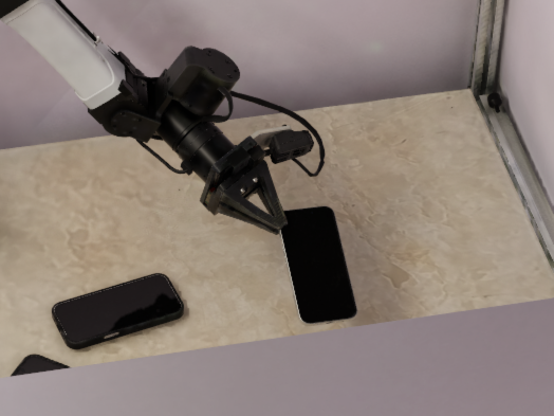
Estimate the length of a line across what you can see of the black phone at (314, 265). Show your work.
True span: about 7.2 cm
Edges: (287, 272), (345, 259)
Span in the image = sqrt((345 - 287)^2 + (272 - 259)^2) = 59 px
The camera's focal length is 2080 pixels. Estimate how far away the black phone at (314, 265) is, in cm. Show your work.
Distance = focal length * true span / span in the image = 2080 * 7.2 / 59 = 253.8 cm
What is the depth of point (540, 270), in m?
2.585
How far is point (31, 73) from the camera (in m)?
2.733
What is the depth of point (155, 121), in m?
2.447
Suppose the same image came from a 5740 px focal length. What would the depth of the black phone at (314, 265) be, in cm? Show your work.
Distance = focal length * true span / span in the image = 5740 * 7.2 / 59 = 700.5 cm
